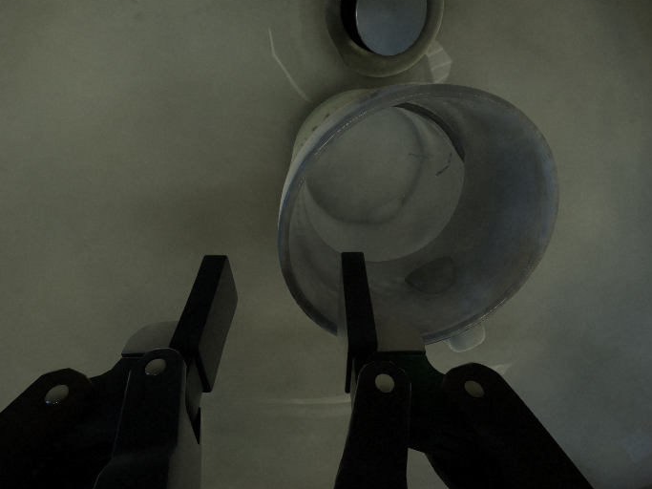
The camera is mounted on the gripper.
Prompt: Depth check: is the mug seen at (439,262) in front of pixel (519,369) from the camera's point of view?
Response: Yes

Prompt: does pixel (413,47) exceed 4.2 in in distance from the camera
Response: Yes

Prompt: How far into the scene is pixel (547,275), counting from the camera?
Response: 0.247 m

